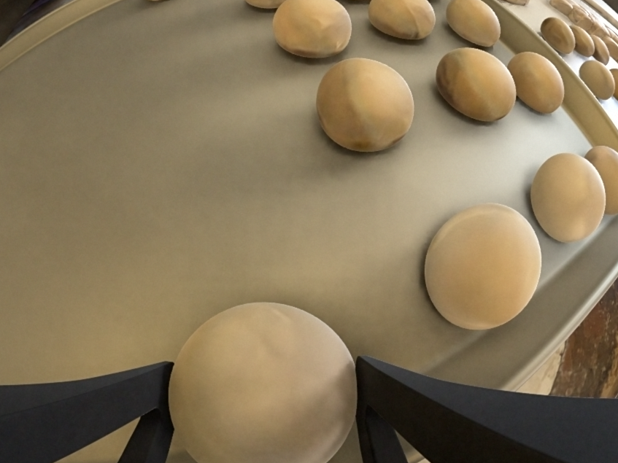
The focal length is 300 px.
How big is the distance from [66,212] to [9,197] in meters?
0.07

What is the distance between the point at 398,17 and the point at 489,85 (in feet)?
0.29

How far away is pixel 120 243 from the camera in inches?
5.00

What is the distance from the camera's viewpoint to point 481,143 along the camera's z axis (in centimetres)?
15.8

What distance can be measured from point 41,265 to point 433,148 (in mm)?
234

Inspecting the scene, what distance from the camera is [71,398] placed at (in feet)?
0.10

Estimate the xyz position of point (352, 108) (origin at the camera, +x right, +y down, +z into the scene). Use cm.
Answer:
(1.9, -5.4, 12.1)

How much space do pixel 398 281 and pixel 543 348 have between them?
72 millimetres

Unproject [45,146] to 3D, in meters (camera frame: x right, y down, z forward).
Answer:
(-0.193, -0.062, 0.151)

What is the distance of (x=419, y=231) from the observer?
0.439 ft

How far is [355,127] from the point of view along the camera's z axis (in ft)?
0.41

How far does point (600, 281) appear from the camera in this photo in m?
0.10

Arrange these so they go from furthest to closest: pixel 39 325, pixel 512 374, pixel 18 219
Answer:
1. pixel 18 219
2. pixel 39 325
3. pixel 512 374

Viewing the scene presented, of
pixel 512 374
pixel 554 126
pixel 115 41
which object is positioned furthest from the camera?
pixel 115 41

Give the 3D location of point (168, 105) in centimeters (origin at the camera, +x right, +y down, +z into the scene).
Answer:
(-8.8, -8.0, 16.2)

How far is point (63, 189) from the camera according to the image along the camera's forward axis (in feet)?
0.45

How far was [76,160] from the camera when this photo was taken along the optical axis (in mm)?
146

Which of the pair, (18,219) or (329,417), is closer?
(329,417)

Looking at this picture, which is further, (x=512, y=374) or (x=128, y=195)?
(x=128, y=195)

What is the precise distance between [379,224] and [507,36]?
25.6cm

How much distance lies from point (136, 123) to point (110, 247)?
8.3cm

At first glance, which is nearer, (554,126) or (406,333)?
(406,333)

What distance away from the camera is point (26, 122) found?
0.16 metres
